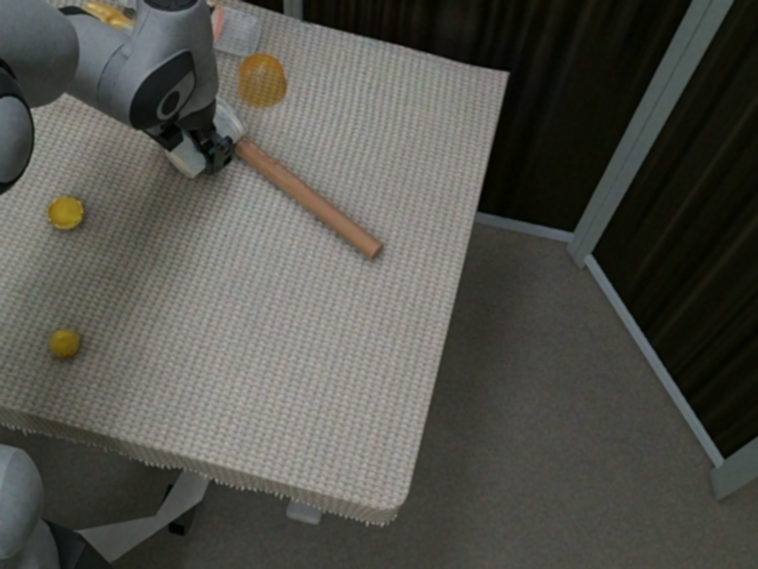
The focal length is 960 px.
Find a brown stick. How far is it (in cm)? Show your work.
Location: (320, 203)
Edge pixels: (238, 142), (379, 253)
Apparent size = sqrt((379 - 238)^2 + (253 - 142)^2) = 179 px
Real size: about 27.0 cm
Distance = focal length * real size / apparent size = 960 * 27.0 / 179 = 144.8 cm
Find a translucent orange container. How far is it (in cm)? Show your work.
Location: (265, 87)
Edge pixels: (261, 53), (261, 107)
Apparent size = 107 - 53 = 54 px
Real size: about 8.0 cm
Distance = focal length * real size / apparent size = 960 * 8.0 / 54 = 142.2 cm
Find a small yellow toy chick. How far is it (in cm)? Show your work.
Location: (62, 348)
Edge pixels: (64, 329), (64, 359)
Apparent size = 359 - 329 = 30 px
Real size: about 4.1 cm
Distance = focal length * real size / apparent size = 960 * 4.1 / 30 = 131.2 cm
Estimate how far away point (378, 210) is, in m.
1.393
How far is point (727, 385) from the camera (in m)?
1.840
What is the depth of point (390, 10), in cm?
166.9
